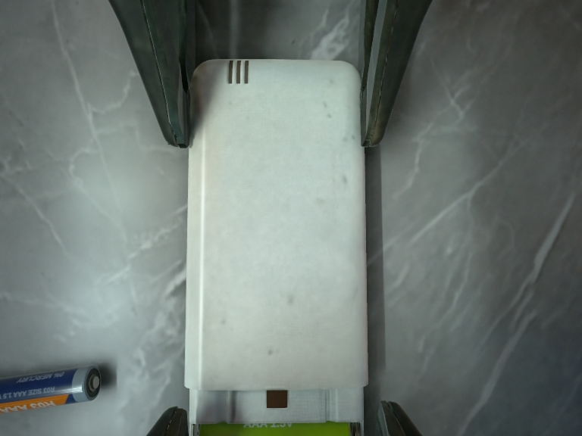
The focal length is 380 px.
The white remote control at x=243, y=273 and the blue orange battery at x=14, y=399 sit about 78 mm from each other.
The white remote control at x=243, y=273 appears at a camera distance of 107 mm.
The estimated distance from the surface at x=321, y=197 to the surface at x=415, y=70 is 59 mm.
